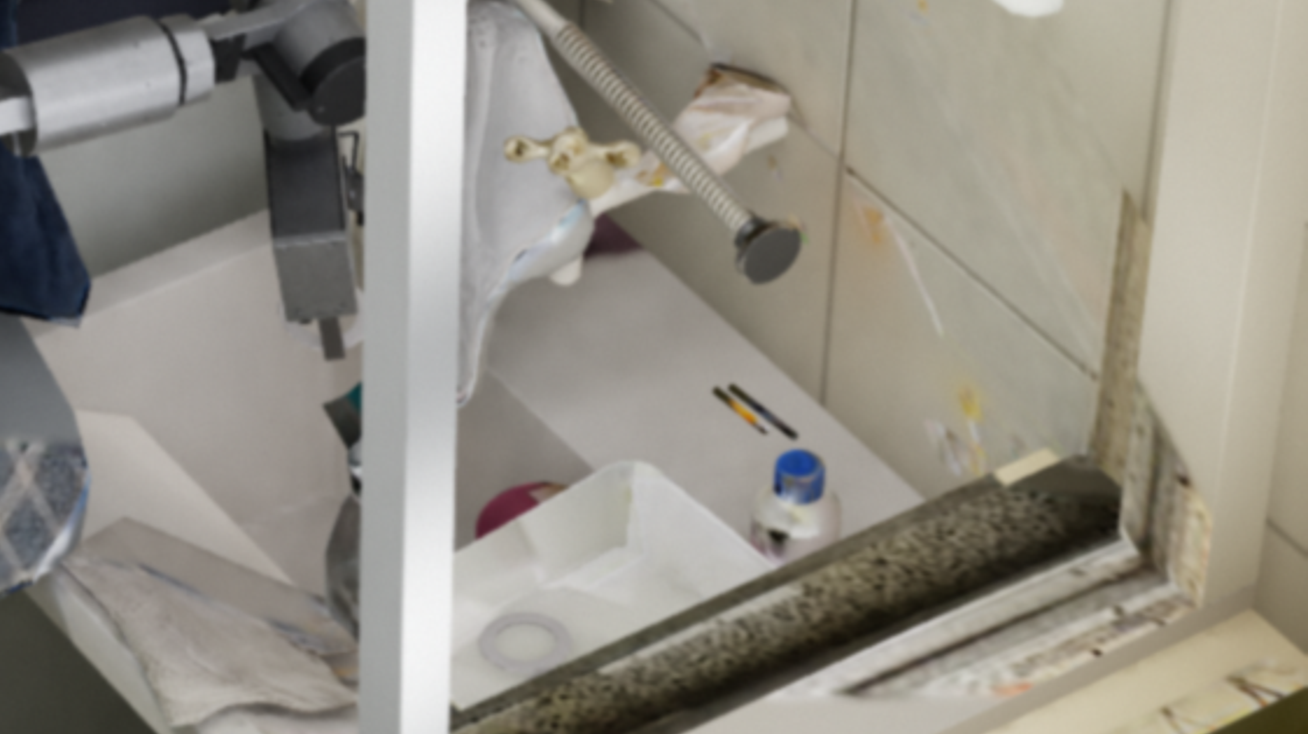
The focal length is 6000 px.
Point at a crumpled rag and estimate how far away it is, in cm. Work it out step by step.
Position in the image: (208, 625)
Opposite edges: (93, 598), (354, 705)
Size in pixels = √((354 − 93)² + (705 − 598)²) = 282 px
Physical size ≈ 17.5 cm
Depth = focal length × physical size ÷ size in pixels = 6000 × 17.5 ÷ 282 = 372.3 cm
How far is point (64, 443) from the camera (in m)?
3.757
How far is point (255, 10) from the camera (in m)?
3.334
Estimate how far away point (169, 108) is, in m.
3.296
